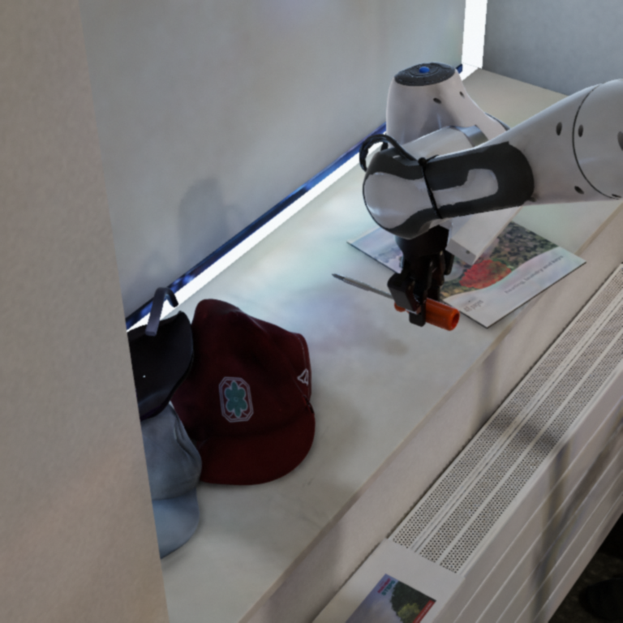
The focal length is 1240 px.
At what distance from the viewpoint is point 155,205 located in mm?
1634

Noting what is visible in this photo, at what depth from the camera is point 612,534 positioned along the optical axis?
243.0cm

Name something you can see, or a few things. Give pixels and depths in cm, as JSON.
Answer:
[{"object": "orange screwdriver", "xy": [448, 313], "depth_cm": 158.2}, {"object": "black cap", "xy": [168, 360], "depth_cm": 156.3}]

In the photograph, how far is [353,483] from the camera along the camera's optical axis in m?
1.489

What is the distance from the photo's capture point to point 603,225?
190.0 centimetres

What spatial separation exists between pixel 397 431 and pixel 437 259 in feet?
0.726

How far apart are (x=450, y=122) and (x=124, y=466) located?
0.543 m

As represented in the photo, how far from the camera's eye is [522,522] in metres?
1.724

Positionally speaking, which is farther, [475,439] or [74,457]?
[475,439]

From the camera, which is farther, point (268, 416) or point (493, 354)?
point (493, 354)

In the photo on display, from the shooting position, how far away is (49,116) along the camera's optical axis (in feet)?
2.765

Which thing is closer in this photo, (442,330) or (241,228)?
(442,330)

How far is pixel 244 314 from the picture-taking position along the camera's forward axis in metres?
1.565

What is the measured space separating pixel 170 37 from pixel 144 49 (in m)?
0.046

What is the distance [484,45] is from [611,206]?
0.478 meters

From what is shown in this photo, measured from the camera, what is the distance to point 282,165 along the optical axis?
6.066 ft

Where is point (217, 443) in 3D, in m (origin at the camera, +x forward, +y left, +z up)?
(1.516, 0.114, -0.161)

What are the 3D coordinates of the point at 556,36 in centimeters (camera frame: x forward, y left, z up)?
(215.2, -42.5, 47.6)
